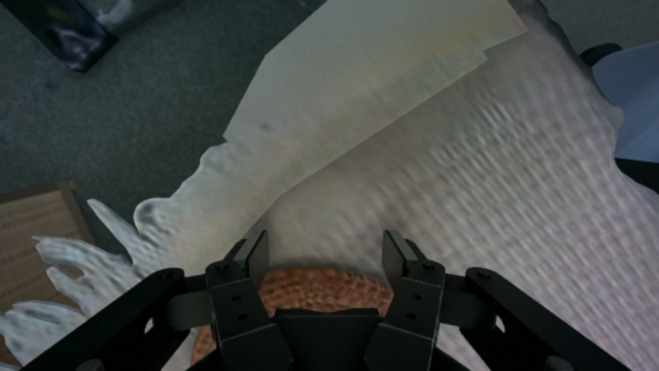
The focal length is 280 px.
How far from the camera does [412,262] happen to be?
11.5 centimetres

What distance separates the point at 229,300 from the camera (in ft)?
0.254

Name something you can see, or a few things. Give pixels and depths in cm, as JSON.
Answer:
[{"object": "black box", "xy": [71, 29], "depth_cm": 76.5}]

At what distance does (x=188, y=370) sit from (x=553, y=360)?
8.3 centimetres

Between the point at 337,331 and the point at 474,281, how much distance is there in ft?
0.176

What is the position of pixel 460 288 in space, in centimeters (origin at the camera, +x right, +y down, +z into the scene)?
(4.8, 3.7, 10.2)

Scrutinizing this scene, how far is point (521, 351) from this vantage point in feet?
0.254

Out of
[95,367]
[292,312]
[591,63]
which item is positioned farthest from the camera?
[591,63]

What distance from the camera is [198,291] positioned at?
0.099 metres

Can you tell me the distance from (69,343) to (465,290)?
0.117 meters

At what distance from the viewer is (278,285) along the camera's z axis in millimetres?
159

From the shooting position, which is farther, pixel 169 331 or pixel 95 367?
pixel 169 331

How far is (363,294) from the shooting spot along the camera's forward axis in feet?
0.528

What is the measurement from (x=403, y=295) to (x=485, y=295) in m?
0.032

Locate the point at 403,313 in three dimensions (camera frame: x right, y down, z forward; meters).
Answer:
(0.019, 0.033, 0.073)

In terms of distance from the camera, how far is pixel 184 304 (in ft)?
0.321

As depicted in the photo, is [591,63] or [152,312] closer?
[152,312]

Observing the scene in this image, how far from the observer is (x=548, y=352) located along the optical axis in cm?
6.9
